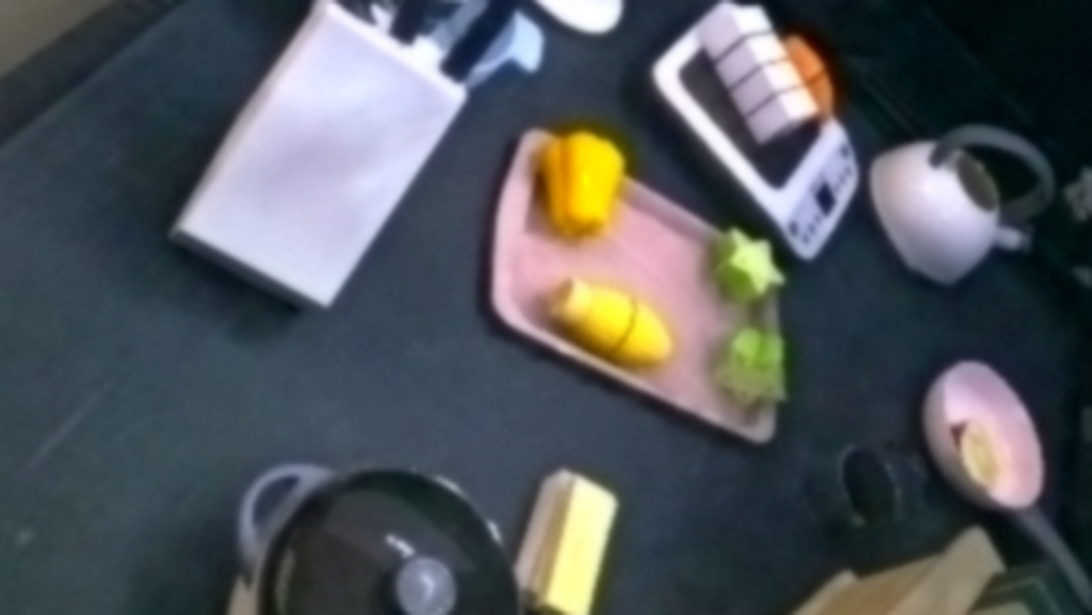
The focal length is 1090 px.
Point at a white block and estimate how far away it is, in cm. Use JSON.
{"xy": [347, 100], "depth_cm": 47.0}
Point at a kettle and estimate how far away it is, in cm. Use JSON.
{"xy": [936, 203], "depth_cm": 87.0}
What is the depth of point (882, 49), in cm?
96.1
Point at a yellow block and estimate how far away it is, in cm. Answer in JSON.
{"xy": [568, 571], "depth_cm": 54.1}
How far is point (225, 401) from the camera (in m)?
0.501
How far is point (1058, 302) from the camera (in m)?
1.056
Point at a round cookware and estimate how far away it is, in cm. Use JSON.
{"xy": [433, 603], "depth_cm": 42.9}
